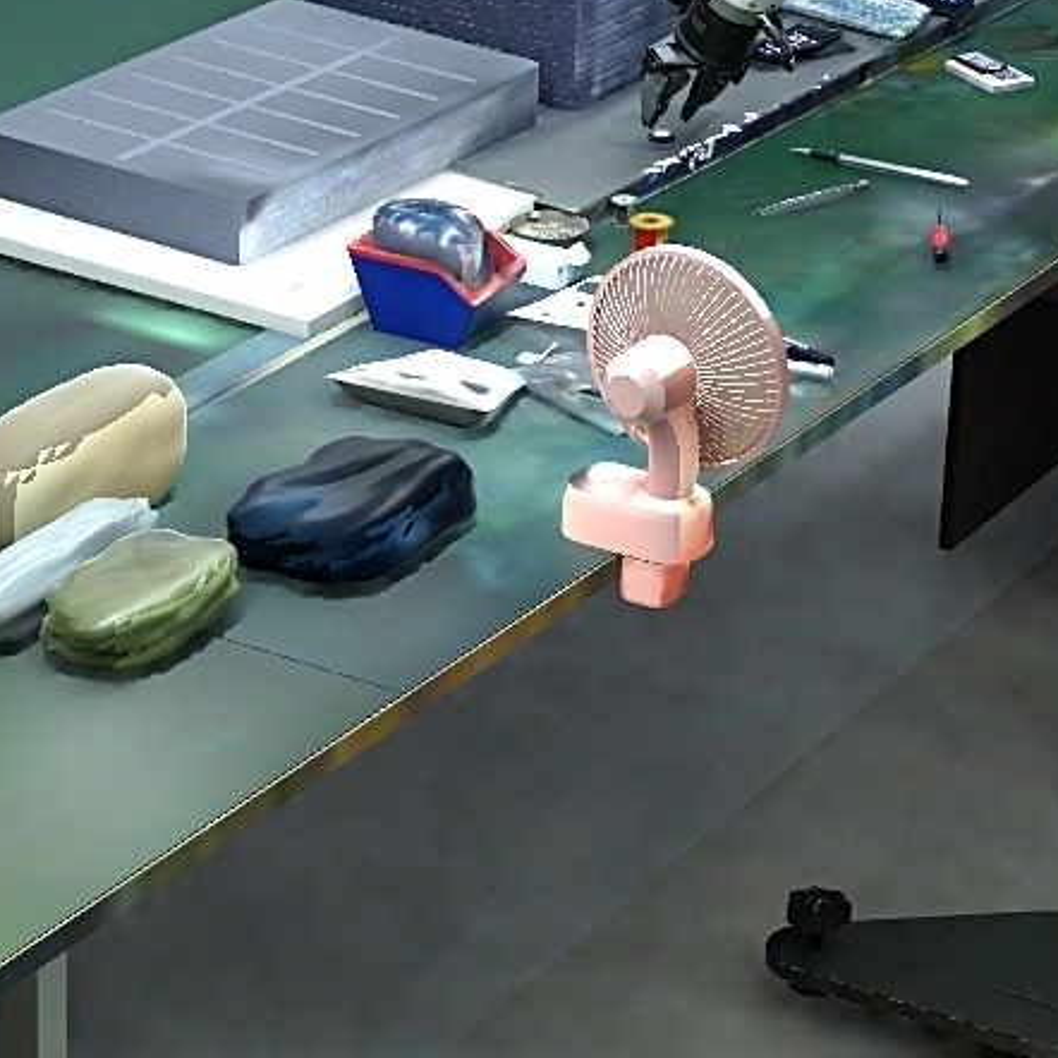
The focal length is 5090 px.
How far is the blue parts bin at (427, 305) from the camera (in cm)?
467.4
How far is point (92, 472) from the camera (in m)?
4.03
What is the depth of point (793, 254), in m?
4.73
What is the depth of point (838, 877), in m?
5.30
